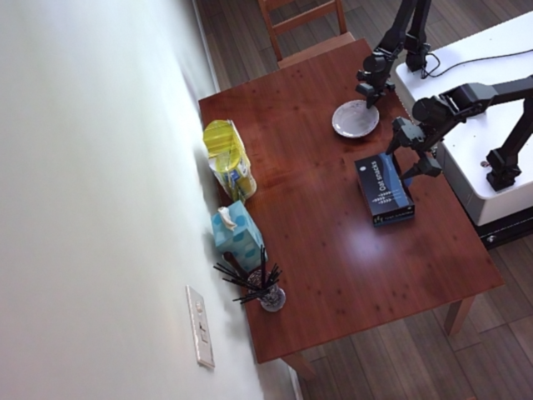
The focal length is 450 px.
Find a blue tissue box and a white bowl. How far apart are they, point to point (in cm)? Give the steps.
Blue tissue box: at (241, 229), depth ≈ 136.2 cm
White bowl: at (351, 116), depth ≈ 178.0 cm
Offset across the image ≈ 58.6 cm
Depth offset = 178.0 − 136.2 = 41.8 cm
Total distance = √(offset across the image² + depth offset²) = √(58.6² + 41.8²) = 72.0 cm
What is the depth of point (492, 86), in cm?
109.2
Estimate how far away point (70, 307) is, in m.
0.576
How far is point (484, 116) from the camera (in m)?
1.634
